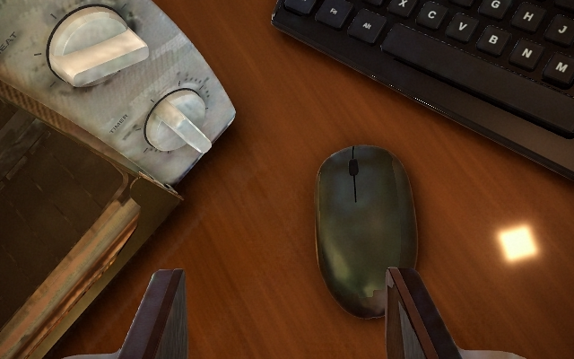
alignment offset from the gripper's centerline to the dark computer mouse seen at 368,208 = right 41 mm, down 42 mm
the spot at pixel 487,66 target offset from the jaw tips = right 107 mm, up 25 mm, forward 213 mm
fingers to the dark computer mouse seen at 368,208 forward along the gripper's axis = 178 mm
